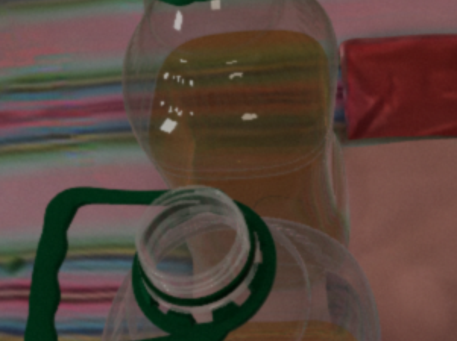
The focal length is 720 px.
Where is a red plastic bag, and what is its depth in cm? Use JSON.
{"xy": [410, 91], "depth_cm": 59.3}
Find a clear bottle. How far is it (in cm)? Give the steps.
Location: (190, 88)
Endpoints: (123, 100), (329, 18)
Size in pixels = √((329 − 123)² + (100 − 18)²) = 222 px
Actual size ≈ 11.9 cm
Distance from the camera = focal length × actual size / size in pixels = 720 × 11.9 / 222 = 38.6 cm
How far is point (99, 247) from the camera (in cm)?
55.6
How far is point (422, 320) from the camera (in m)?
0.498
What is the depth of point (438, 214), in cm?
54.1
